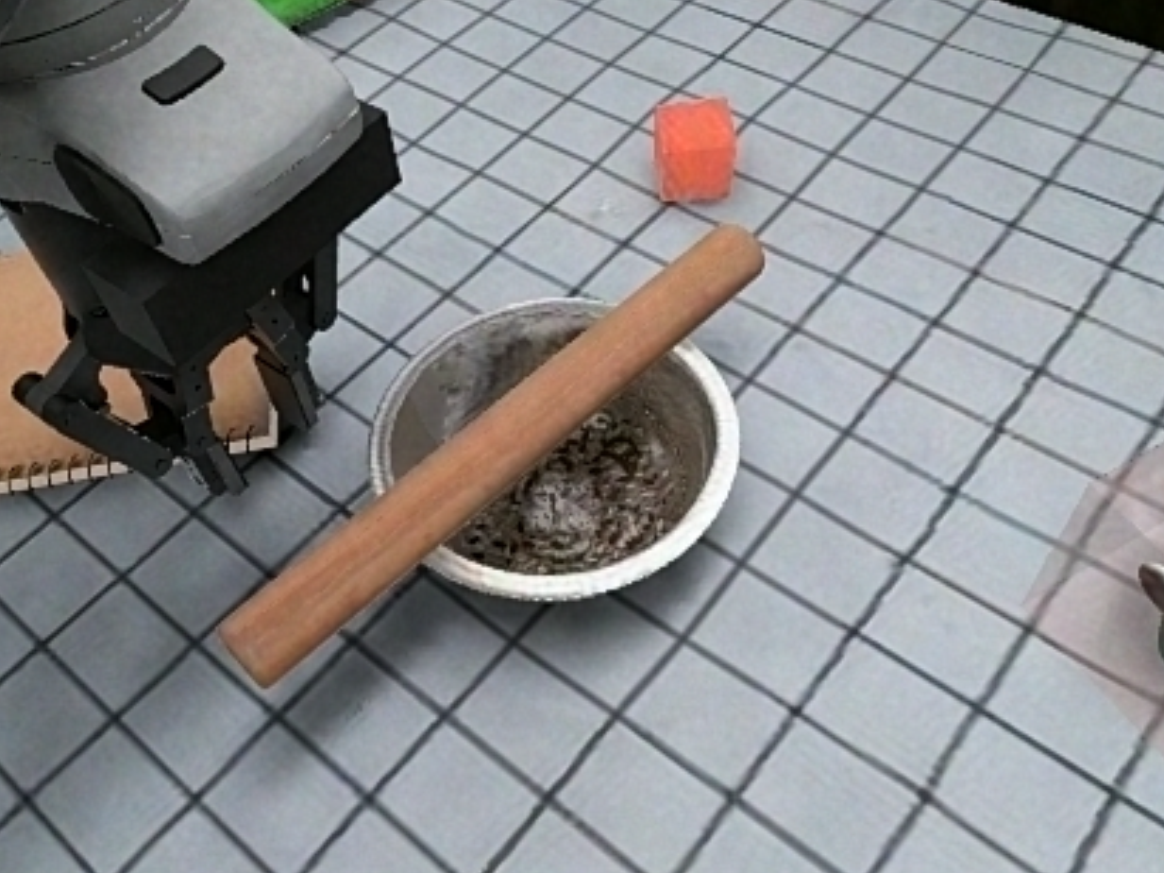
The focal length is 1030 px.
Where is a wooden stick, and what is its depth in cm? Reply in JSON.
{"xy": [536, 420], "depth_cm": 35.7}
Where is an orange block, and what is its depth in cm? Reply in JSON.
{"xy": [706, 168], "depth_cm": 50.6}
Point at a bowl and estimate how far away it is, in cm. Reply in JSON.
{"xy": [706, 463], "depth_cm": 38.5}
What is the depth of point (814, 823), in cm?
34.1
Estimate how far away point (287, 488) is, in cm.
43.9
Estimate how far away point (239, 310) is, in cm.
28.2
